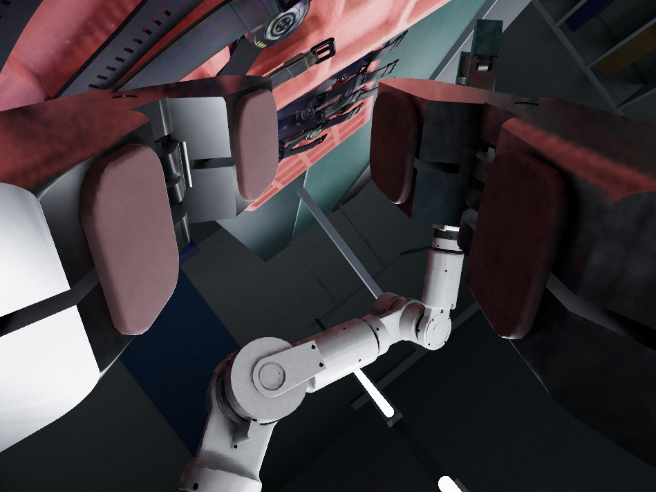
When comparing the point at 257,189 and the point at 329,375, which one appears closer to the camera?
the point at 257,189

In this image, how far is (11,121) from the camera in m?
0.064

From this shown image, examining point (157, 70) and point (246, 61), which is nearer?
point (157, 70)

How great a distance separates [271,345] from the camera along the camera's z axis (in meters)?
0.433

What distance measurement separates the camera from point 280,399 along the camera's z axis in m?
0.411

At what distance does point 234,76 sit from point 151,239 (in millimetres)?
87

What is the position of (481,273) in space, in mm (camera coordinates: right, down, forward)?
(29, 5, 76)

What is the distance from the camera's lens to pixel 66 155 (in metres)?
0.052

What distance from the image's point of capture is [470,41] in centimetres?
112.8

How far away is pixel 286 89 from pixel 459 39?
98.2 centimetres

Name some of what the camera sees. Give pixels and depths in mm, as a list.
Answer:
- watch (183,54): 169 mm

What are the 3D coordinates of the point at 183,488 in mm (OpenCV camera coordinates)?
(-143, 241, 395)

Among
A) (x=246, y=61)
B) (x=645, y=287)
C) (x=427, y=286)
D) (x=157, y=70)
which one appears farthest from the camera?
(x=427, y=286)

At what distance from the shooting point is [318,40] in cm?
25.6

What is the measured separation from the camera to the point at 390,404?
3.585 feet

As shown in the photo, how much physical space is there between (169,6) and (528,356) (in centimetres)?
16.5

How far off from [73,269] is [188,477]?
1.404ft

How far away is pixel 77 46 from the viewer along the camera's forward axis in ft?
0.506
